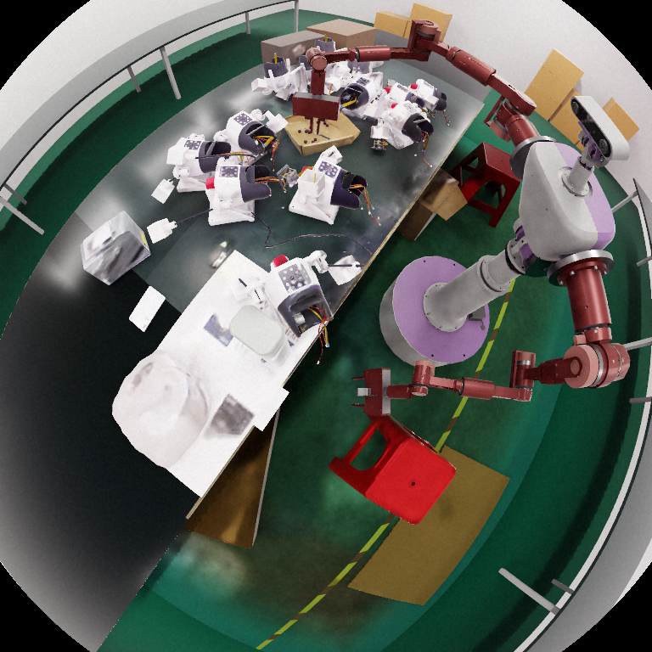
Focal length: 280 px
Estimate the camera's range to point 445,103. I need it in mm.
891 mm, roughly.

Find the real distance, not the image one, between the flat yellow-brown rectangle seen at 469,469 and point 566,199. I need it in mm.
I'd say 1576 mm.

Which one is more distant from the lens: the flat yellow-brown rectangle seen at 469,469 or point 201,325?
The flat yellow-brown rectangle seen at 469,469 is farther.

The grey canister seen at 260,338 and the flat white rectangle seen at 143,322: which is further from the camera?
Looks like the flat white rectangle.

